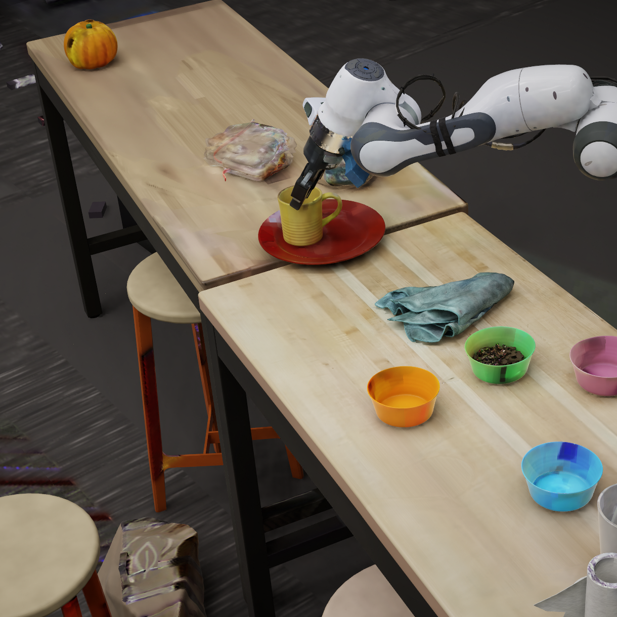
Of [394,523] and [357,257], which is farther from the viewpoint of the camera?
[357,257]

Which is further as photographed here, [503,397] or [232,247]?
[232,247]

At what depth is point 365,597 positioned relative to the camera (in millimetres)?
2204

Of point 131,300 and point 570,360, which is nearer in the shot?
point 570,360

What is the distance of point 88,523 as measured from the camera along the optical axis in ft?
7.904

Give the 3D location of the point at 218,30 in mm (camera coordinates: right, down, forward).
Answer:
(-258, -796, 3678)

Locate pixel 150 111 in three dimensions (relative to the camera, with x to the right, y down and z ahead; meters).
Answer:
(-0.398, -0.497, 3.244)

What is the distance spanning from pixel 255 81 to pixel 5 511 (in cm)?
139.6

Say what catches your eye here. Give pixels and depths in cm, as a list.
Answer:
- yellow mug (307,217): 256.7 cm
- small orange pumpkin (91,48): 345.2 cm
- teal cloth (418,308): 233.8 cm
- light grey hollow cylinder (601,596): 149.2 cm
- red plate (363,235): 261.8 cm
- orange bowl (397,402): 214.7 cm

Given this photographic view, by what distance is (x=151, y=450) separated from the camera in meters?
3.274

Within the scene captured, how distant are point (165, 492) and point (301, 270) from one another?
113.8cm

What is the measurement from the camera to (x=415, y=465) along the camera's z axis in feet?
6.594

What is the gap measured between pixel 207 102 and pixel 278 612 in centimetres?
127.8

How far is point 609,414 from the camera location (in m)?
2.077

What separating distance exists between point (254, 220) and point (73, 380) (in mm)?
1396

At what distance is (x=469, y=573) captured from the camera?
180.2cm

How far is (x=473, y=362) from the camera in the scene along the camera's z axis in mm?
2161

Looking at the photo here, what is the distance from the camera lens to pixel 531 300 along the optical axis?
2.383 metres
